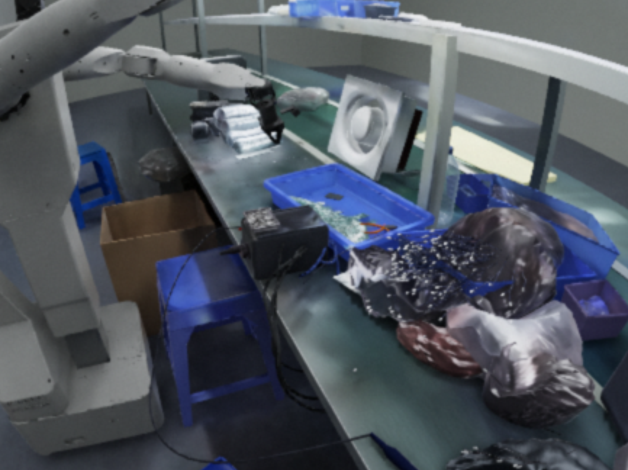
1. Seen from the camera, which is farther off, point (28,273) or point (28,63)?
The more distant is point (28,273).
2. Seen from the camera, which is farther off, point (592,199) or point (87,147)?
The more distant is point (87,147).
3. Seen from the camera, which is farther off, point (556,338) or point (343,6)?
The more distant is point (343,6).
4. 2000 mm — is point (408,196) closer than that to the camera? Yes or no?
Yes.
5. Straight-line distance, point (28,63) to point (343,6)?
Around 936 mm.
